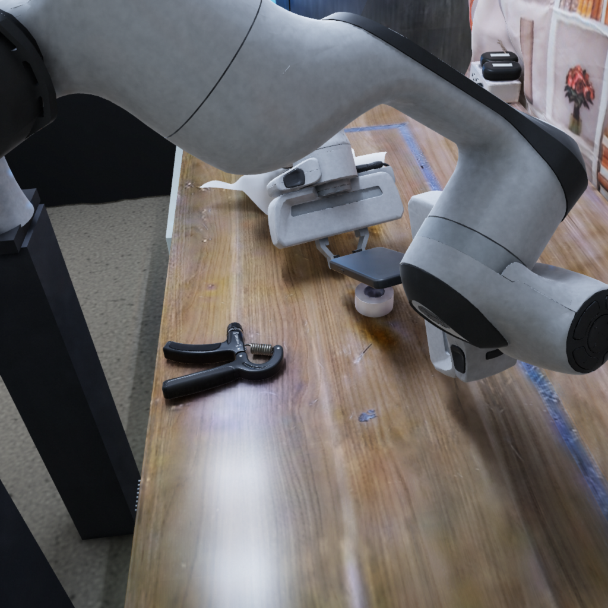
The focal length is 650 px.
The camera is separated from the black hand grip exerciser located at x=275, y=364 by 811 mm.
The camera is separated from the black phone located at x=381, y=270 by 798 mm.
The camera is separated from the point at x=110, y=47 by 366 mm.
